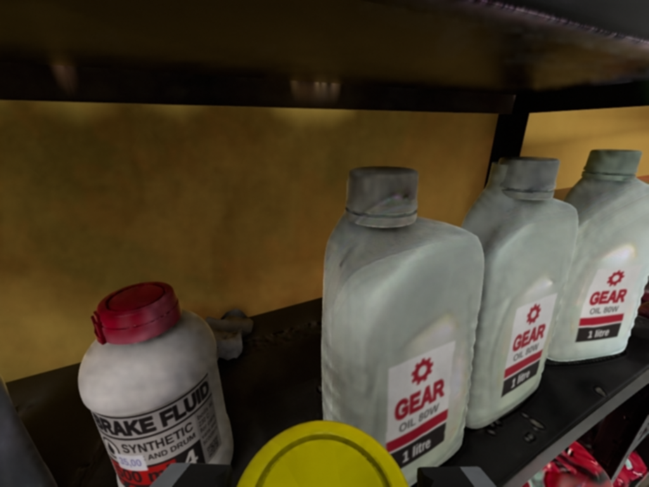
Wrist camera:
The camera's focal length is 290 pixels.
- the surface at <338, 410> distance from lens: 18.5 cm
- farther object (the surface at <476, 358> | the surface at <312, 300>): The surface at <312, 300>
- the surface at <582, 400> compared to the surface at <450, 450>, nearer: The surface at <450, 450>
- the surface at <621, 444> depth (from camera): 44.8 cm
